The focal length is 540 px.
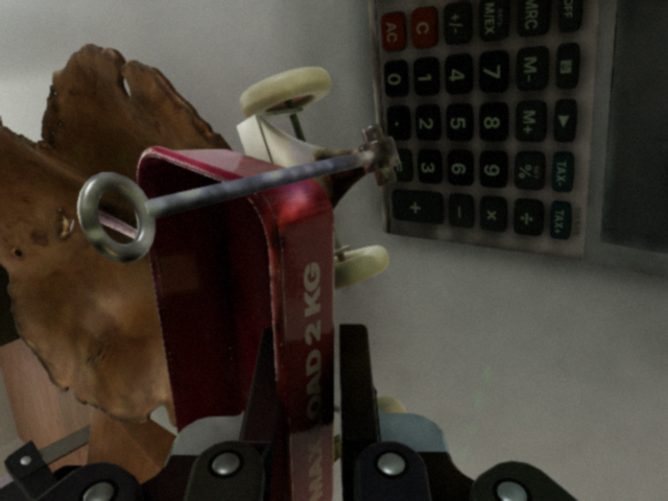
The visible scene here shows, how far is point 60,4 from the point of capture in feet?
1.207

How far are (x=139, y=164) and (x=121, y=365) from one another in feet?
1.059

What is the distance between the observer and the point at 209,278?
0.139 meters

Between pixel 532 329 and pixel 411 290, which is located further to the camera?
pixel 411 290

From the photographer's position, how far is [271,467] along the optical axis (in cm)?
9.2

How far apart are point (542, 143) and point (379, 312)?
127mm

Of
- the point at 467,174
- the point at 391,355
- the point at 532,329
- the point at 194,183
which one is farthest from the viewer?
the point at 391,355

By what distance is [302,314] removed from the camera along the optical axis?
10.4cm

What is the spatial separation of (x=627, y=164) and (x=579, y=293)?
0.063 m

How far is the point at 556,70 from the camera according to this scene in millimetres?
182

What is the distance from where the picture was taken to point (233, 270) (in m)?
0.138

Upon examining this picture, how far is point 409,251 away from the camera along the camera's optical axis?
0.263 meters

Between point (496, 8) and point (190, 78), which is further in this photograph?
point (190, 78)

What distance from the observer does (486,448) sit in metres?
0.273

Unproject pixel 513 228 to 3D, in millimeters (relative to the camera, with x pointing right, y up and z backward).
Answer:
(71, 9, -212)

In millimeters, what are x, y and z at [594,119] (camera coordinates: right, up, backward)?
(88, 44, -181)

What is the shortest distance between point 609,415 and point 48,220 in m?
0.387

